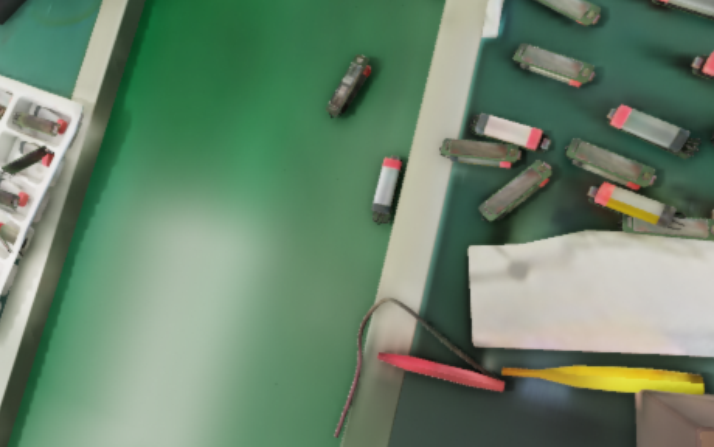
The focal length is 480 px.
(1) What's the distance to the battery module at <480, 149> from the camera position? Report lengths in centimeters. Answer in a sentence.
Solution: The depth is 43.1 cm.
(2) What's the range from the camera to the spot at <407, 219>? Report lengths in centimeters. Tell me briefly.
Solution: Roughly 45.3 cm from the viewpoint.
(3) The spot at <356, 346> — depth? Report lengths in centimeters. Answer in a sentence.
Solution: The depth is 47.6 cm.
(4) depth from camera for the spot at <202, 107>
Report lengths in centimeters. Tell me briefly.
Solution: Roughly 57.5 cm from the viewpoint.
(5) camera to the spot at <151, 210> distance pls
Report lengths in centimeters. Tell me briefly.
Solution: About 57.4 cm from the camera.
(6) Which of these two is further from the camera: the spot at <6, 421>, the spot at <415, 176>? Answer in a sentence.
Solution: That's the spot at <6, 421>.
